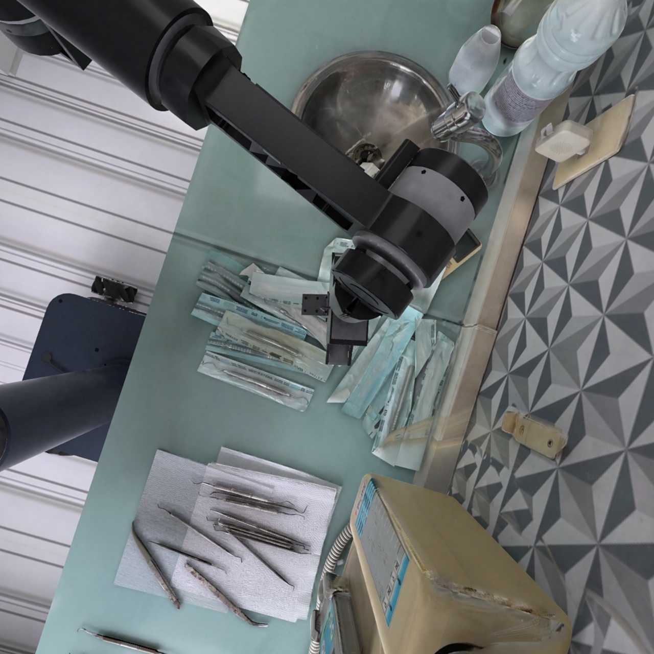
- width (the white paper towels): 12.0 inches
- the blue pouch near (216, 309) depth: 25.3 inches
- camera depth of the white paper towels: 25.5 inches
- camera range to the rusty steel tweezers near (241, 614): 25.1 inches
